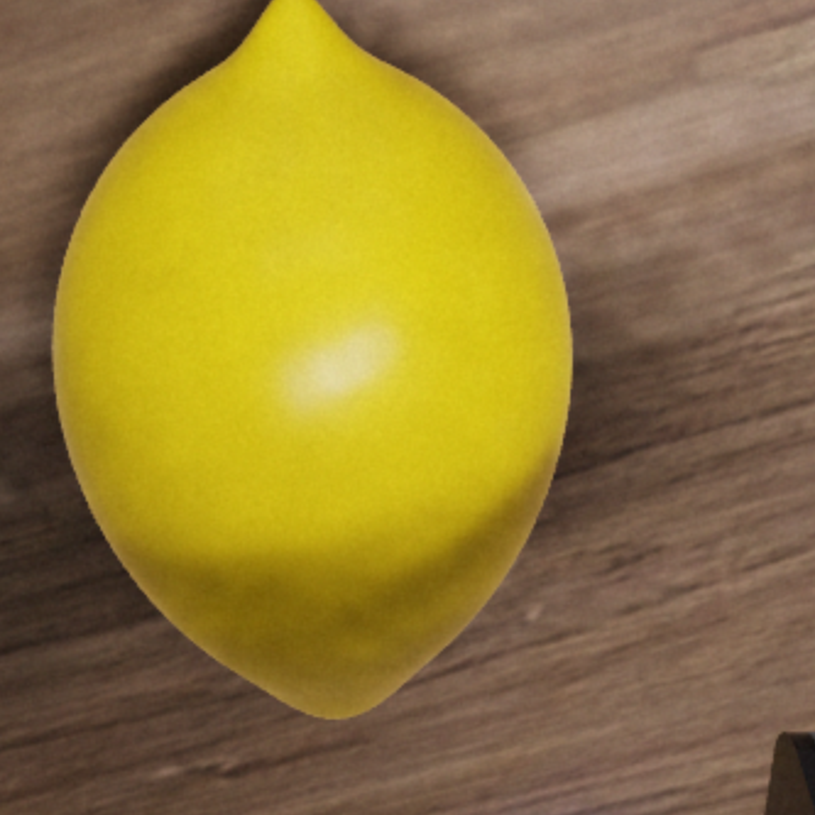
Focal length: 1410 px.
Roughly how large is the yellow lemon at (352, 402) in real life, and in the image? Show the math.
Actual span ≈ 6.1 cm
Opposite edges: (111, 161), (513, 563)
Span in the image = √((513 - 111)² + (563 - 161)²) = 569 px
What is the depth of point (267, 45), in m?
0.145
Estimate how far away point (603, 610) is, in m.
0.222
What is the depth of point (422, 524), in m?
0.144
